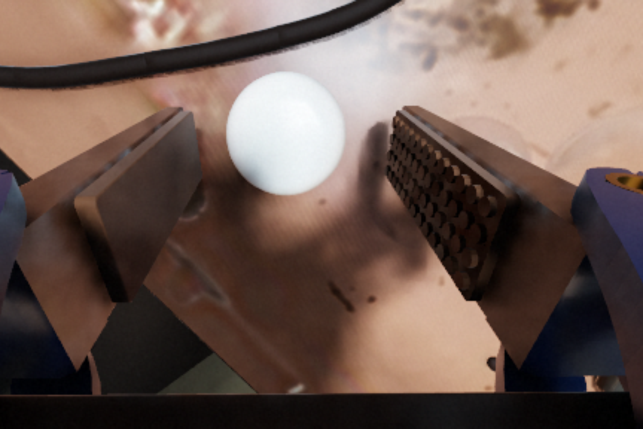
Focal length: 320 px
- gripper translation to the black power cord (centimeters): 2 to the right; 3 up; 2 forward
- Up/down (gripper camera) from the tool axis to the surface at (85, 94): up
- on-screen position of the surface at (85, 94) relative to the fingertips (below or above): above
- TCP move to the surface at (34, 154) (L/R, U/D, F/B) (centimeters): 9 to the left; 1 down; 1 forward
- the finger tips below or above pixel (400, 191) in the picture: above
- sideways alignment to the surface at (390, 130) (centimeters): 3 to the right
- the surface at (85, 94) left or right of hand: left
